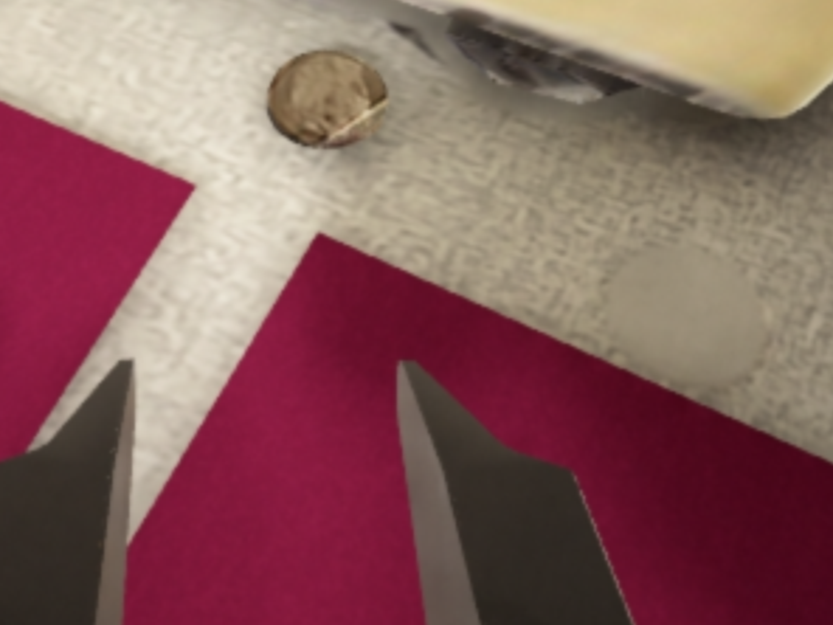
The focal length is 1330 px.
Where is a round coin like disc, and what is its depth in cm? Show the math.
Pixel: (341, 116)
Endpoints: (268, 99), (387, 99)
Size in the image = 387 - 268 = 119 px
True size: about 2.2 cm
Distance from the camera = focal length * true size / size in the image = 1330 * 2.2 / 119 = 24.6 cm
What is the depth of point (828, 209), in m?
0.240
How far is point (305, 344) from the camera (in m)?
0.223
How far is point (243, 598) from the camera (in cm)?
20.0
